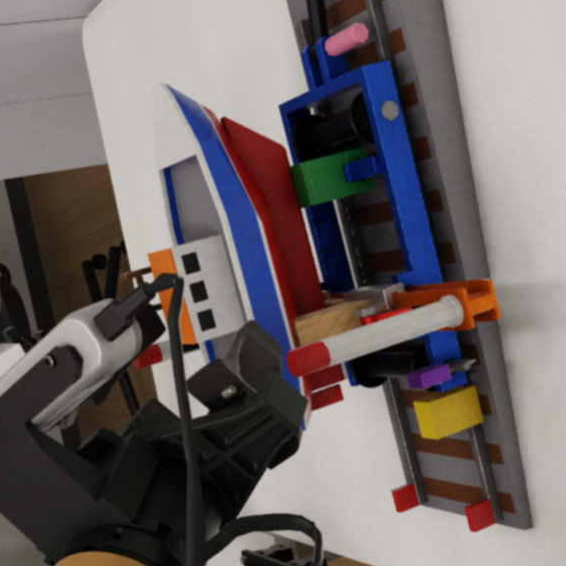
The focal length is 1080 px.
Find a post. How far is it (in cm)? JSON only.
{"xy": [358, 337], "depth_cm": 57.1}
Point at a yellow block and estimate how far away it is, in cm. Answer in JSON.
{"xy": [457, 404], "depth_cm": 69.8}
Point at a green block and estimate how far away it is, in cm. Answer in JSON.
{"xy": [312, 183], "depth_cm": 68.7}
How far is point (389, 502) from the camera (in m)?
0.875
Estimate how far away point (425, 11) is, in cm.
66.7
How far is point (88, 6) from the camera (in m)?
1.275
